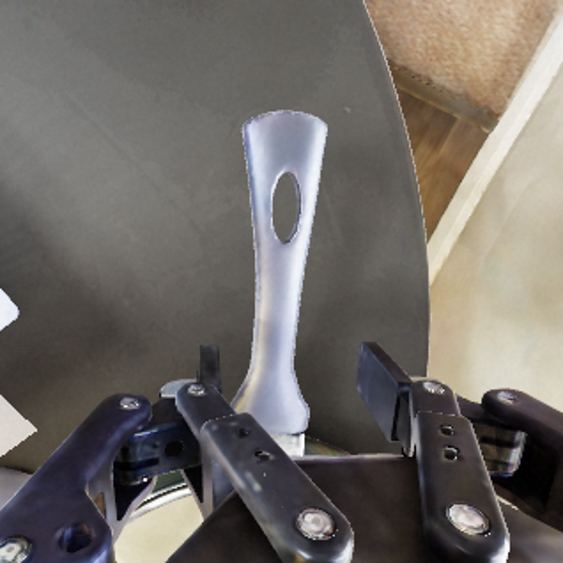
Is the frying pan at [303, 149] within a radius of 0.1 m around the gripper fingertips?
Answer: Yes.
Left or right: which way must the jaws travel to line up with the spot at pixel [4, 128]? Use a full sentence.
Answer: To center on the spot at pixel [4, 128], the arm must translate left.
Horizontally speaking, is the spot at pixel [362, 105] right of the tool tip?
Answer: Yes.
